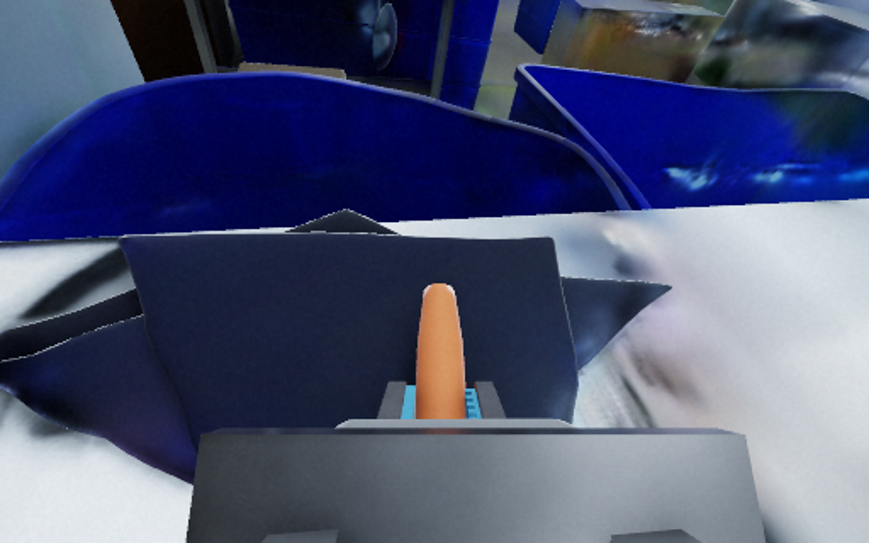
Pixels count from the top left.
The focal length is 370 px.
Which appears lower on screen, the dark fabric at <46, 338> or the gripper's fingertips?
the gripper's fingertips
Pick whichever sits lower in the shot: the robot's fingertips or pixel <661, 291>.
the robot's fingertips
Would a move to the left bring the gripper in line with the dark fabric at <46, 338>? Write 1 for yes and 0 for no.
1
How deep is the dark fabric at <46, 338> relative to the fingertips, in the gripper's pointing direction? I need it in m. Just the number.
0.030
